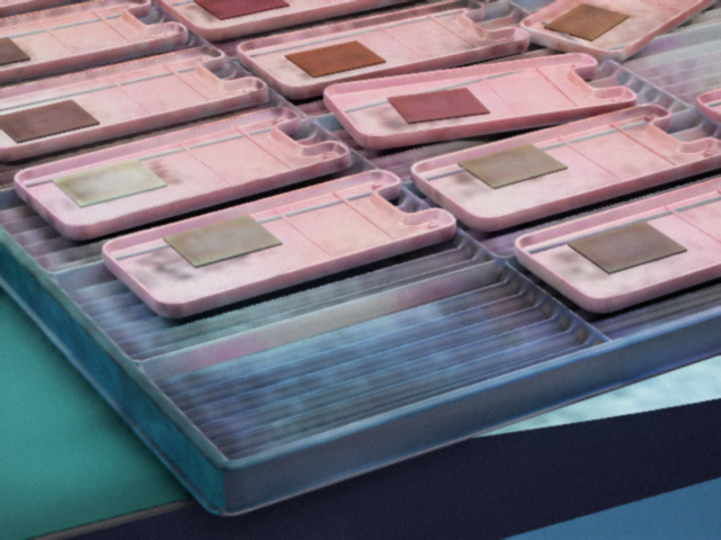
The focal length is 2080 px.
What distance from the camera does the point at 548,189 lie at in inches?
25.95

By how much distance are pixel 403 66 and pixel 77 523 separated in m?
0.269

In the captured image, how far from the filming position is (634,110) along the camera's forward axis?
0.707m

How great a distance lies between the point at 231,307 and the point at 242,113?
5.11 inches

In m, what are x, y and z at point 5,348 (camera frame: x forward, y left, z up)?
(0.588, 0.101, -0.022)

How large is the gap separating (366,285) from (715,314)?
4.01 inches

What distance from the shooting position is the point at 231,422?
543 millimetres

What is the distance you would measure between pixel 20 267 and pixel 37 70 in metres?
0.141

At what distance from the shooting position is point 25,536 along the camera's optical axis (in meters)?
0.511

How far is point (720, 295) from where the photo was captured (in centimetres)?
61.2

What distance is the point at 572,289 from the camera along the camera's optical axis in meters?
0.598

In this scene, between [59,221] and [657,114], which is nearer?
[59,221]

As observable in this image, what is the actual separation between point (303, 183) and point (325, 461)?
0.156 m

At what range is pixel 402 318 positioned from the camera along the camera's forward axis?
592mm

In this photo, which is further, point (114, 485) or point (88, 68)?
point (88, 68)

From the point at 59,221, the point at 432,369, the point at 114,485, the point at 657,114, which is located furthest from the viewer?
the point at 657,114

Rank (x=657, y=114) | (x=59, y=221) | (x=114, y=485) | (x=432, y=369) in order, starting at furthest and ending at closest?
(x=657, y=114), (x=59, y=221), (x=432, y=369), (x=114, y=485)

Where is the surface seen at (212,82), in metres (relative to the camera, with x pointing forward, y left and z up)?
(0.719, 0.051, 0.065)

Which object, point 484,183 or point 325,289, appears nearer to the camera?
point 325,289

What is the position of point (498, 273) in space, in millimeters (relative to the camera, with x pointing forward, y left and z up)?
(615, -41, -1)

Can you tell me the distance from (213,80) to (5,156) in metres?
0.087

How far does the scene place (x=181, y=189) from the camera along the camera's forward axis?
2.137 feet

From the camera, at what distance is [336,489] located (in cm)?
54.5
